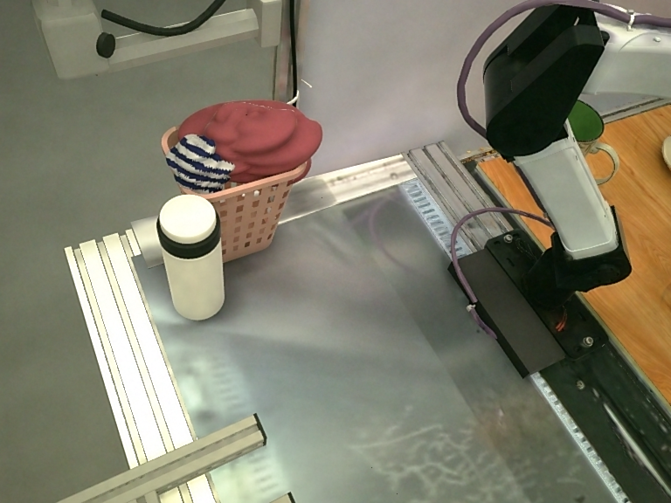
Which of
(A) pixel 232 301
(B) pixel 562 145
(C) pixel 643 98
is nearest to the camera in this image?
(B) pixel 562 145

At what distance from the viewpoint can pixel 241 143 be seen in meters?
0.589

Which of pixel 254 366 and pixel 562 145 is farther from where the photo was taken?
pixel 254 366

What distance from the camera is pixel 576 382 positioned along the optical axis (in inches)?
28.43

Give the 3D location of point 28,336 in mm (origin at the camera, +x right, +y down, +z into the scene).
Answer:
(-791, 219, 1435)

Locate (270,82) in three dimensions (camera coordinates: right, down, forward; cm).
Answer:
(-7.9, -20.6, 67.8)

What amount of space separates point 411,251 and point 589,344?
263 millimetres

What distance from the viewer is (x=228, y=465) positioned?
1.993 ft

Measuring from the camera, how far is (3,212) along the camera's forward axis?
5.353 feet

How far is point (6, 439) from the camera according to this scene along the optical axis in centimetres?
129.1

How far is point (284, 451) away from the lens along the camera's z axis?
62.3 centimetres

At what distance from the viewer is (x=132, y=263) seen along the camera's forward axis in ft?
2.433

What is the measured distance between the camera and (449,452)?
648 millimetres

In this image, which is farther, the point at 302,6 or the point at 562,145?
the point at 302,6

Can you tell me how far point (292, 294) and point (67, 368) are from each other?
939 mm

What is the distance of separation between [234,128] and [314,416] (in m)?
0.338

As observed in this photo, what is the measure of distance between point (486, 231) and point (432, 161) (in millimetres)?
155
